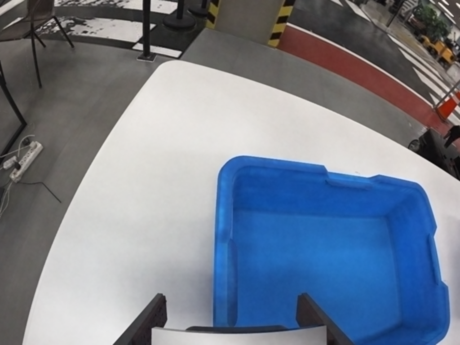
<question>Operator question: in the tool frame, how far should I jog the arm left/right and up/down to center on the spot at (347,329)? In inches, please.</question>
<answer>5.8 inches to the right; 4.0 inches down</answer>
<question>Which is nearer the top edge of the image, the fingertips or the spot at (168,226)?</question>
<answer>the spot at (168,226)</answer>
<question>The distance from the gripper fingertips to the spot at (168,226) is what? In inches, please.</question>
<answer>5.6 inches</answer>
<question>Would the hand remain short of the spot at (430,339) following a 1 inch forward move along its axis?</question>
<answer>yes</answer>
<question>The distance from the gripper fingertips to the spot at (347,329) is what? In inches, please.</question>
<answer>8.1 inches</answer>
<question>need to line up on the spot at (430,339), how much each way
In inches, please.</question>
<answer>9.7 inches to the right; 4.6 inches down</answer>
